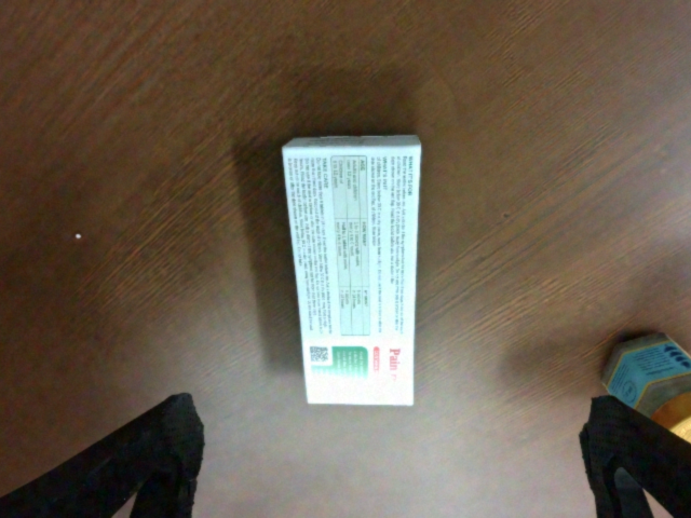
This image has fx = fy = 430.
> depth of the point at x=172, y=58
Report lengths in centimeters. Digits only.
17.3
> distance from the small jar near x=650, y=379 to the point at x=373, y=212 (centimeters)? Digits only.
14.2
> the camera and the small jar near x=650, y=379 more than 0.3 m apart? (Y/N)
N
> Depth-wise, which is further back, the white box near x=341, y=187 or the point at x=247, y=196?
point at x=247, y=196
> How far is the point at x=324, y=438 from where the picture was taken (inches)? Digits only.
9.8
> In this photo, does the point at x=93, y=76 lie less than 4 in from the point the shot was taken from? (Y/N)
N
